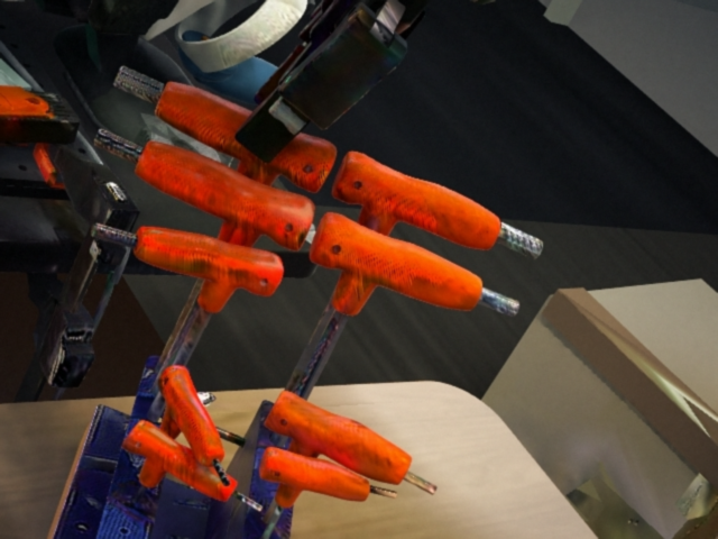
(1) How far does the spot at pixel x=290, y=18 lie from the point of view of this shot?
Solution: about 34.0 in
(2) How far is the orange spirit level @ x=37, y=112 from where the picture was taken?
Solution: about 30.2 in
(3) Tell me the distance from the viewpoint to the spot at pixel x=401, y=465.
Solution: about 23.9 in
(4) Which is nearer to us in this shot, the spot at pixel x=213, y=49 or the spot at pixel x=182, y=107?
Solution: the spot at pixel x=182, y=107
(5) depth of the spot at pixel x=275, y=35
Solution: about 33.8 in
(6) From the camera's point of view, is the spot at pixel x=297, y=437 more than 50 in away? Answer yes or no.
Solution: no
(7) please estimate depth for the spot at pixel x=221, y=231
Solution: about 24.8 in
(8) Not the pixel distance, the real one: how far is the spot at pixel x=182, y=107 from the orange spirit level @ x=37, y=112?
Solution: about 7.5 in
